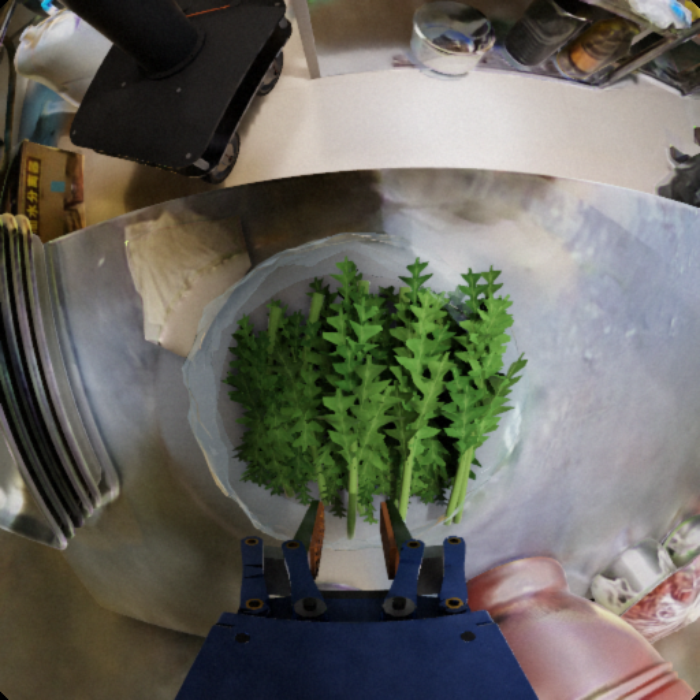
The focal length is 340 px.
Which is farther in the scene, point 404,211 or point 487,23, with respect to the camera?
point 487,23

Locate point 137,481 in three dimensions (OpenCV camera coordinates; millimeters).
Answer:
(-227, 141, 292)

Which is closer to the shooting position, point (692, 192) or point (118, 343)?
point (118, 343)

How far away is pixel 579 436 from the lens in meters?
0.27

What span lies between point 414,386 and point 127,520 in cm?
37.0

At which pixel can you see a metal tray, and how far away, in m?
(15, 350), 0.180 m

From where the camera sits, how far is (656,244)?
0.738ft

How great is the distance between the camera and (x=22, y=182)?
61.9 cm

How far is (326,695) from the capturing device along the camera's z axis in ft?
0.15

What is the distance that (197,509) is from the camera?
0.974 ft

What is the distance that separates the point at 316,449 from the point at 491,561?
25.7 centimetres

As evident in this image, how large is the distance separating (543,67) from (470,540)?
4.848ft

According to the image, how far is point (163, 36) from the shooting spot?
40.3 cm

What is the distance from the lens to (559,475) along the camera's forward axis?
28.5 centimetres

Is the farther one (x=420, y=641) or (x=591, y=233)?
(x=591, y=233)

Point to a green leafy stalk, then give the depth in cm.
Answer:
(350, 350), 21.5 cm

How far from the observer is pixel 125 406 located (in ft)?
0.88

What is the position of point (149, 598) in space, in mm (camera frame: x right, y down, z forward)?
(-307, 381, 353)

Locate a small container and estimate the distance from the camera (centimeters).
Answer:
(656, 565), 26.8 centimeters

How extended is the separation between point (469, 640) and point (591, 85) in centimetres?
163.5
